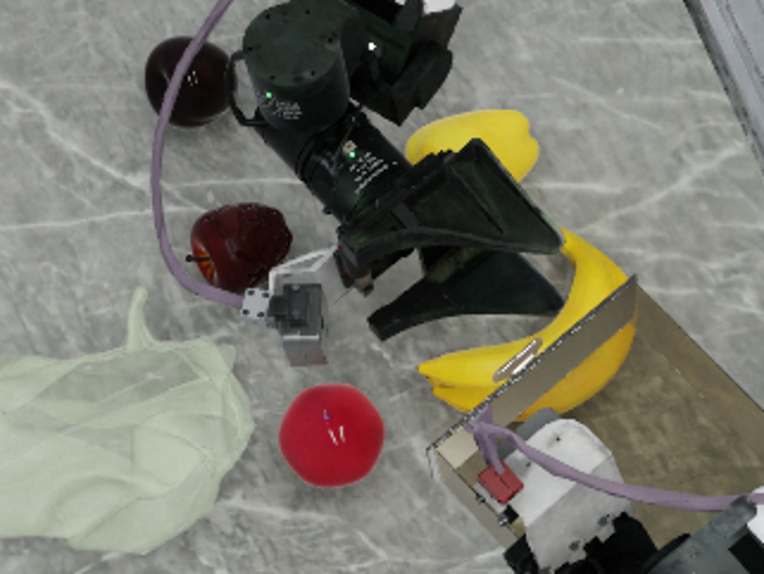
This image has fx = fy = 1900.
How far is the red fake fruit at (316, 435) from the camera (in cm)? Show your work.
Actual span ≈ 7.1 cm
Edge pixels: (279, 435), (384, 435)
Apparent span = 384 - 279 = 105 px
Depth = focal length × actual span / apparent span = 1900 × 7.1 / 105 = 128.5 cm
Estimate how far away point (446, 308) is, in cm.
120.3
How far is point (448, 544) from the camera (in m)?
1.316
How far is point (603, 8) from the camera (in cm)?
146.2
